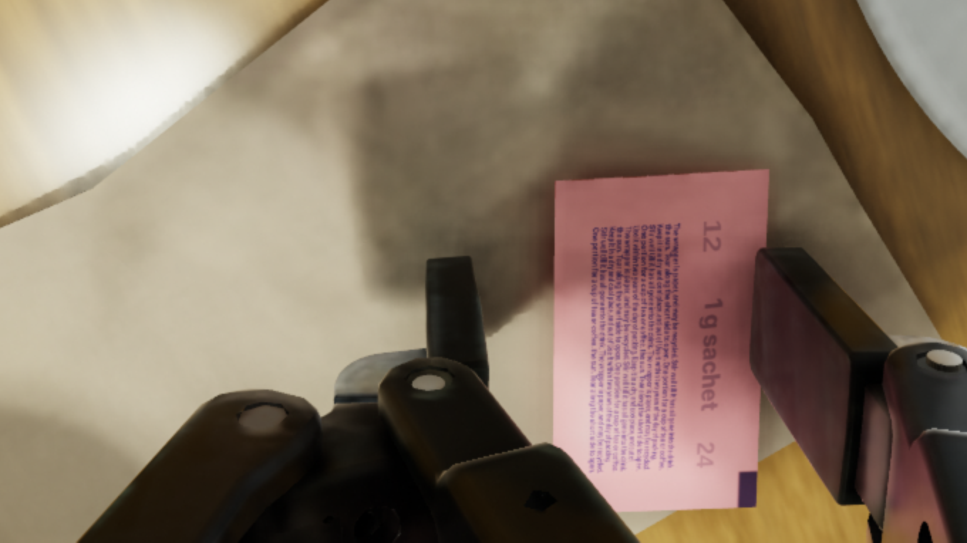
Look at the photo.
Q: left or right to line up w/ the point at 19,323?
A: left
Q: what's the in-plane offset to the point at 890,195 from the tool tip's line
A: right by 46 millimetres, up by 15 millimetres
Q: How much further along its pointing direction must the tool tip go to reach the level of the point at 19,323?
A: 6 millimetres
Q: How far ahead of your fingertips is the point at 890,195, counting only the way the gripper faces?
A: 5 millimetres
